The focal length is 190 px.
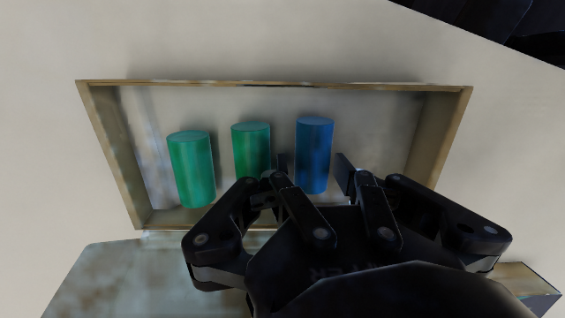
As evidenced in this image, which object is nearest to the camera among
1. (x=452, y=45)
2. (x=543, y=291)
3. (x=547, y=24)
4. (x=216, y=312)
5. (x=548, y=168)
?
(x=216, y=312)

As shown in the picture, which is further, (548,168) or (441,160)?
(548,168)

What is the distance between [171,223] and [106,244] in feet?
0.159

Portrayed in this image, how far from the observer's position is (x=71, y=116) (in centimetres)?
17.5

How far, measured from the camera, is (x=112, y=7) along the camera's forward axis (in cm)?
14.3

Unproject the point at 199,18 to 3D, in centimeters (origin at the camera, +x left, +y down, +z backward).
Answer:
(6.4, -10.7, -14.7)

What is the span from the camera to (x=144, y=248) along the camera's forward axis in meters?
0.164

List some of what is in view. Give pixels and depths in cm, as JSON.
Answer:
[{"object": "green cylinder", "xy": [192, 177], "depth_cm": 15.1}, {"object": "blue cylinder", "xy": [309, 132], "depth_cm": 14.1}]

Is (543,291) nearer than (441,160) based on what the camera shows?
No

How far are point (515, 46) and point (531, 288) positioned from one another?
0.527 metres

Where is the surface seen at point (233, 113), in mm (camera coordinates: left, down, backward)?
(41, -38, -161)

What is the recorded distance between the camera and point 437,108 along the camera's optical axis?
15.0cm

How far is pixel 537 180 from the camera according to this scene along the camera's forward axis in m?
0.220

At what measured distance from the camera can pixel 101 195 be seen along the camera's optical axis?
8.31 inches

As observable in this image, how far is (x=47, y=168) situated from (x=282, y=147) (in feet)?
0.786

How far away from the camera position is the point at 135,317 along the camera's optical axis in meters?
0.135

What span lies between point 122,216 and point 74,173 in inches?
2.53

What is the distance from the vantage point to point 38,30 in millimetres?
147
